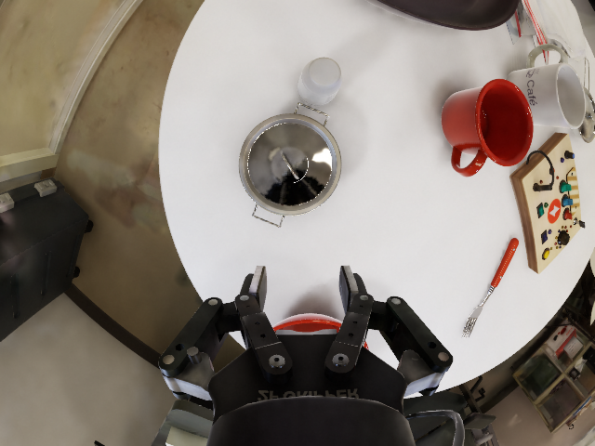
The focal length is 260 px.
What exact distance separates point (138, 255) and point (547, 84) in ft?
4.899

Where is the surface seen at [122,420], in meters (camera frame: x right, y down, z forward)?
(-0.902, 1.016, 0.846)

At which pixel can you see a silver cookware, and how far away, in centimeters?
(295, 174), 23.8 centimeters

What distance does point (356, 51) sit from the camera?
243mm

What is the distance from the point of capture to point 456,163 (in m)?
0.258

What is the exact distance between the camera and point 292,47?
0.242 meters

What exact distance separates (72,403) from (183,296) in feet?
2.900

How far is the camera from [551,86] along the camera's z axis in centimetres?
16.2

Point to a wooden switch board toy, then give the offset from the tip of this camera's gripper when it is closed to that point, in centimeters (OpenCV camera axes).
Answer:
(539, 207), offset (35.5, -6.1, 7.3)

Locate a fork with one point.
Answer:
(499, 270)

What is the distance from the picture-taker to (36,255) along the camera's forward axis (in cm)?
67.4

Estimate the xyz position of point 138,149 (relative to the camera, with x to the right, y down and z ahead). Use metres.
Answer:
(-0.707, -0.328, 0.974)

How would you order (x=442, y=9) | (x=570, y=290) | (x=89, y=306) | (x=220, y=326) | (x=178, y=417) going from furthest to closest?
(x=89, y=306)
(x=570, y=290)
(x=178, y=417)
(x=442, y=9)
(x=220, y=326)

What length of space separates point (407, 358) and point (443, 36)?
347 millimetres

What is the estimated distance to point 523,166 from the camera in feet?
0.891

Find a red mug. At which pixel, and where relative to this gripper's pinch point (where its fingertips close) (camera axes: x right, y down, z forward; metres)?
(501, 134), offset (0.244, -0.146, 0.041)

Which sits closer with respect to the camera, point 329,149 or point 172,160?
point 329,149

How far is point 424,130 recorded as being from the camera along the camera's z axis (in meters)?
0.271

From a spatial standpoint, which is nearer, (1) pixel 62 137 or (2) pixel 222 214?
(2) pixel 222 214

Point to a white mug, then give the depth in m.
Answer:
(544, 96), 0.178 m

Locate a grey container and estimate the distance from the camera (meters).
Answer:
[312, 81], 0.194 meters

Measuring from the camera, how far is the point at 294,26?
233 millimetres

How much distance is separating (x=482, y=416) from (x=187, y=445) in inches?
41.12
